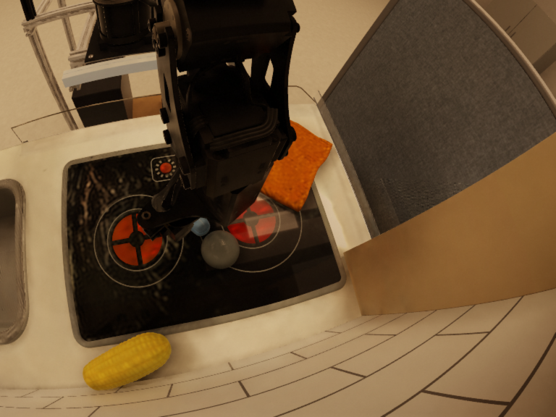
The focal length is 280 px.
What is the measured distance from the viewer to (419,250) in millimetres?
185

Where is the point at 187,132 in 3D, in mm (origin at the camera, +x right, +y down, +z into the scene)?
(-31, -26, 91)

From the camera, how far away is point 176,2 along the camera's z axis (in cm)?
6.1

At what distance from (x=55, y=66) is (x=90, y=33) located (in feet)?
3.707

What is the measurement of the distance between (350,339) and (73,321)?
238mm

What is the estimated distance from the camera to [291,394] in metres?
0.112

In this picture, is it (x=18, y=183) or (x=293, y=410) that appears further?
(x=18, y=183)

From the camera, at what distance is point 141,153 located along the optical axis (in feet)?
0.866

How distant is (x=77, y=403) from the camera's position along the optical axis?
124 mm

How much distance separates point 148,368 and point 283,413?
13.9cm

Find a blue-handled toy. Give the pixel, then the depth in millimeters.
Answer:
(213, 248), 234 millimeters

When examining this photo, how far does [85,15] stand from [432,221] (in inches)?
82.70

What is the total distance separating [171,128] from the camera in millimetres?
100

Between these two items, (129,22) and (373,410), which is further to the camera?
(129,22)

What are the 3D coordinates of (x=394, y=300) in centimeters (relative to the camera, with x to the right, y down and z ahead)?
(10.1, 7.9, 21.6)

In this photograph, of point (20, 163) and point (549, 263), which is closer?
point (549, 263)

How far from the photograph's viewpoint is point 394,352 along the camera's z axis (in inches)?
4.89

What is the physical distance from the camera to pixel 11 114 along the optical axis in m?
0.843

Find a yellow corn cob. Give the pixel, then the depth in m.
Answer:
(150,357), 0.176 m
